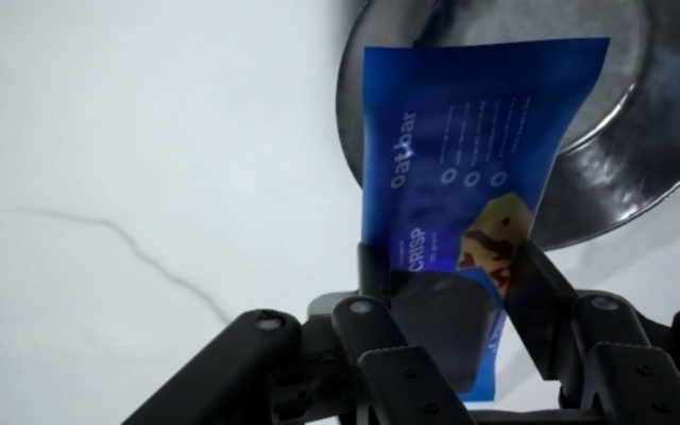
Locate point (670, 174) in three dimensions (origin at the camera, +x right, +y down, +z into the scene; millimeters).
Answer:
(117, -13, 211)

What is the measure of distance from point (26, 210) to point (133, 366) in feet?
0.357

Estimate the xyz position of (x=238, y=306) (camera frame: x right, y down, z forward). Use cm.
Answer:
(-4.9, 4.6, 29.0)

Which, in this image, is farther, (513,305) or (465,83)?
(513,305)

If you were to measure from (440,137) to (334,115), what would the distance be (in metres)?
0.094

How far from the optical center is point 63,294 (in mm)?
284

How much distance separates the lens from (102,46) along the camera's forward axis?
20.6cm

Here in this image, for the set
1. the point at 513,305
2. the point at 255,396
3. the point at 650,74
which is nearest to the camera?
the point at 255,396

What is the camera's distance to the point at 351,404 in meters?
0.122

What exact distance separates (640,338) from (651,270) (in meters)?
0.187

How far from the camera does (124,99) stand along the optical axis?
0.219 metres

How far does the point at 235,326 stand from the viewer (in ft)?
0.380

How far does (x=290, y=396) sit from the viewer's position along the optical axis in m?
0.117

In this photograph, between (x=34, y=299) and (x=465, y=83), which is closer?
(x=465, y=83)

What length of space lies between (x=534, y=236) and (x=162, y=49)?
153 millimetres

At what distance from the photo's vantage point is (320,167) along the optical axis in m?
0.238

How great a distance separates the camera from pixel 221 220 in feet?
0.839
